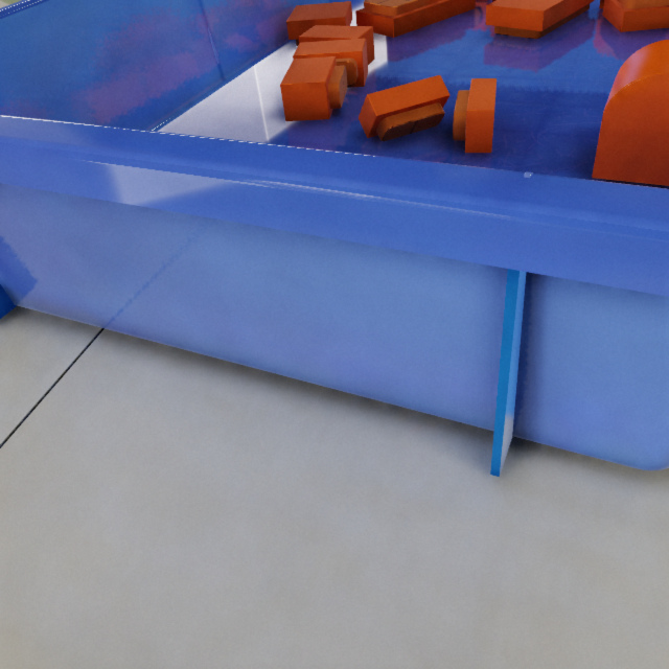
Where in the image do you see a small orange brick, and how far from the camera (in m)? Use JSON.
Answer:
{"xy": [480, 114], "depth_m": 0.220}

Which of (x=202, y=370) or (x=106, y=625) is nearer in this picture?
(x=106, y=625)

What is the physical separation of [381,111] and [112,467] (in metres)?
0.161

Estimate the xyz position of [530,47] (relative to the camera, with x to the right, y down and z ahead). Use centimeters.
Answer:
(9.6, -14.1, 31.1)

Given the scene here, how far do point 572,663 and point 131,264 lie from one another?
0.121m

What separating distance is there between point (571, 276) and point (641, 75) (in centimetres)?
13.1

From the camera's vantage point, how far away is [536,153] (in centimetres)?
22.6

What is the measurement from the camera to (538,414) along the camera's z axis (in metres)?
0.127

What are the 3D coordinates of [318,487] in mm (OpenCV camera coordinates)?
(-3, 32, 132)

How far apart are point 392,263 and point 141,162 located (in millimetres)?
48

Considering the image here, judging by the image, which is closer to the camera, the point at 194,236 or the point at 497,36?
the point at 194,236

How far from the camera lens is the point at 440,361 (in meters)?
0.128

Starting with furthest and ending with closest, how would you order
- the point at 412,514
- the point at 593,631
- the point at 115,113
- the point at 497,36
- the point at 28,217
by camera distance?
the point at 497,36 > the point at 115,113 > the point at 28,217 > the point at 412,514 > the point at 593,631

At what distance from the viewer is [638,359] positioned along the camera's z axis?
10.6 cm

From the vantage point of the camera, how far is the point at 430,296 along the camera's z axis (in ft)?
0.381

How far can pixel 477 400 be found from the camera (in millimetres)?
132

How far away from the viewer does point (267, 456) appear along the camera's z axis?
14.0 cm

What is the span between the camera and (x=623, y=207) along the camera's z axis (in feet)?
0.271
